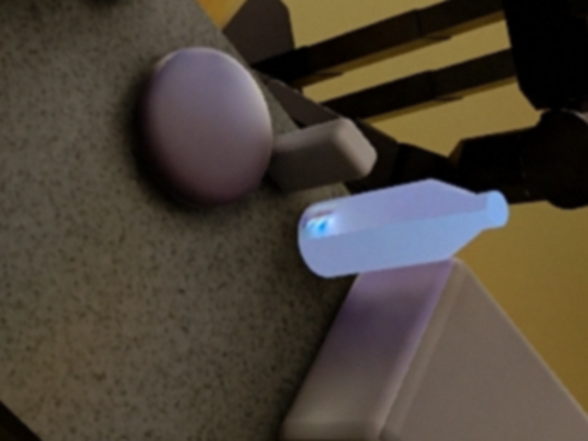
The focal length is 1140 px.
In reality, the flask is 8.4 centimeters wide.
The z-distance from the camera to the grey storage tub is 119.0 centimeters.
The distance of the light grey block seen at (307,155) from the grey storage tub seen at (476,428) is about 33.4 centimeters.
